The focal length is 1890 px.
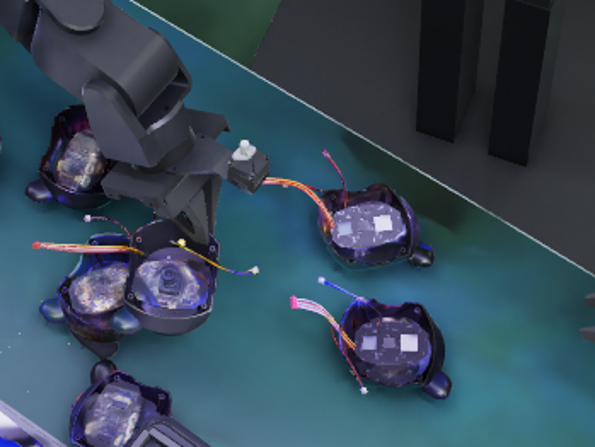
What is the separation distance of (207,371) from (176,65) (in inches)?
12.34

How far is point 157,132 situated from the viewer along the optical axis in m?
1.492

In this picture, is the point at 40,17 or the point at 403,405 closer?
the point at 40,17

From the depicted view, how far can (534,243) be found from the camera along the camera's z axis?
172.4cm

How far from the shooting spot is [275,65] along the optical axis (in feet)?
7.926

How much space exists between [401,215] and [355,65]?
2.317 feet

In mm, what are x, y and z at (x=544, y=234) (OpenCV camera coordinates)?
(298, 13, 2296)

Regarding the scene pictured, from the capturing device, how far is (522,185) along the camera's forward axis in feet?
7.636

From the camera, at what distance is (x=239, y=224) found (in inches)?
68.59

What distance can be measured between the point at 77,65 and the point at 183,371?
33.5cm

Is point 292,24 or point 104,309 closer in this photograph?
point 104,309

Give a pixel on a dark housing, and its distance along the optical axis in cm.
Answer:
(142, 314), 159.2 cm

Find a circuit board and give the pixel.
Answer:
[113, 403]

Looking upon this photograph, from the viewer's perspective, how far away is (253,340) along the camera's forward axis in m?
1.690

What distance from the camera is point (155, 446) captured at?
4.282 feet

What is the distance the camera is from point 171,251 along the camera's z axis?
5.342 feet

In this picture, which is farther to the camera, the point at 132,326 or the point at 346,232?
the point at 346,232

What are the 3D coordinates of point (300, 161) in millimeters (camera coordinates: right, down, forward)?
(3, -58, 1770)

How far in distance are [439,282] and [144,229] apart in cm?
28.1
